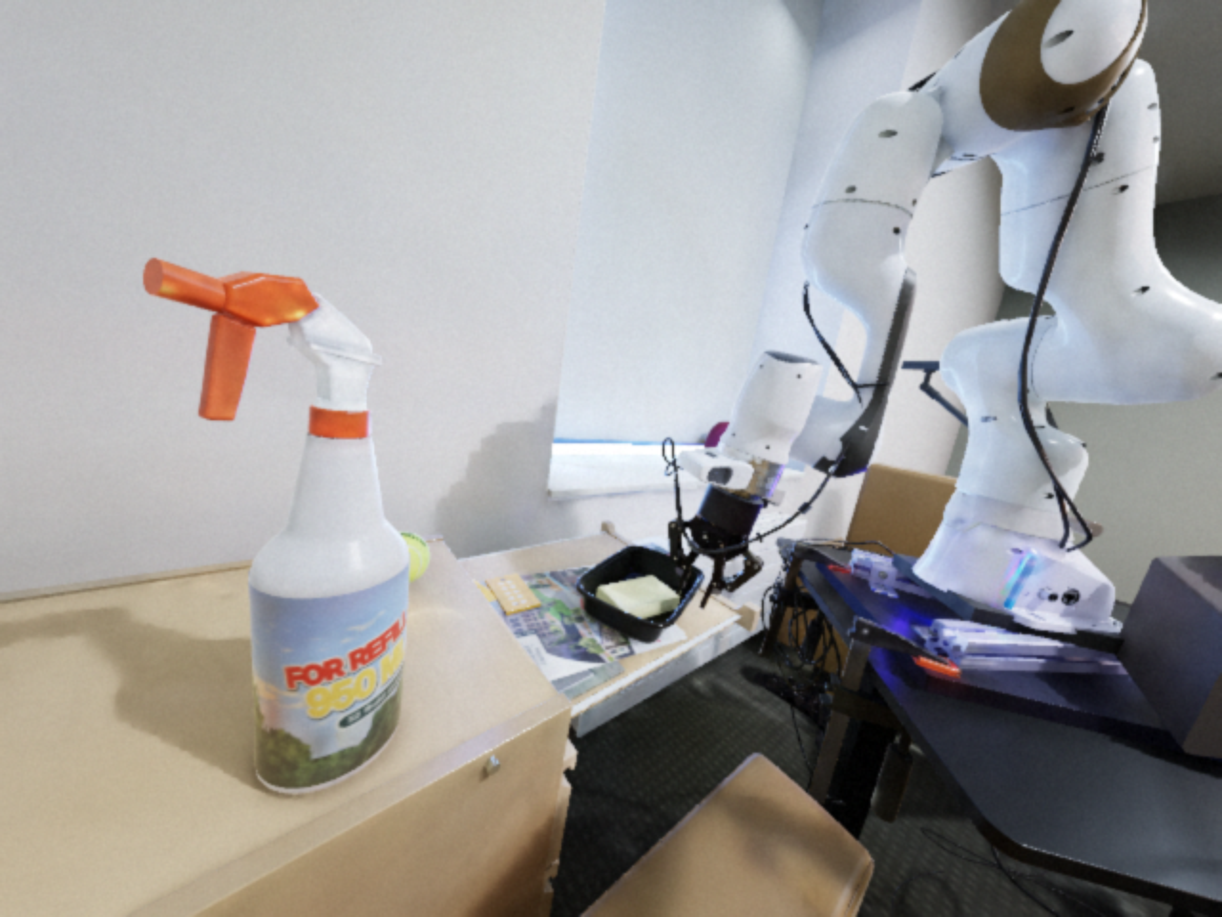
What is the depth value of the spray bottle near 327,587, in mm? Reply in plain English.
Answer: The camera depth at the spray bottle near 327,587 is 212 millimeters.
What distance is there between the spray bottle near 327,587 and the yellow rectangular box near 514,589, in mm? Reply in plain English.
Answer: The distance separating the spray bottle near 327,587 and the yellow rectangular box near 514,589 is roughly 351 millimeters.
From the camera, how far is the yellow rectangular box near 514,589, in mm? Reply in plain English.
Answer: From the lens, the yellow rectangular box near 514,589 is about 542 millimeters away.
What is the longest dimension of the spray bottle near 327,587, in mm? Reply in plain English.
Answer: The span of the spray bottle near 327,587 along its longest direction is 226 millimeters.
